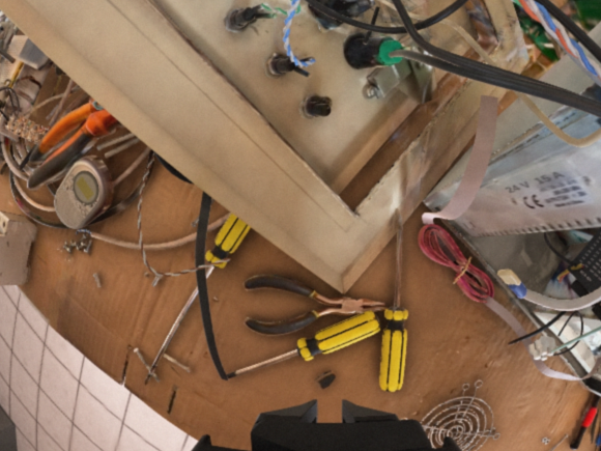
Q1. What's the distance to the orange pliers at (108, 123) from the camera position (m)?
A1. 0.241 m.

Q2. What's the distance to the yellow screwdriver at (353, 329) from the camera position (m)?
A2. 0.231 m.

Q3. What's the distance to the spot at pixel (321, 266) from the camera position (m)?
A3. 0.234 m.

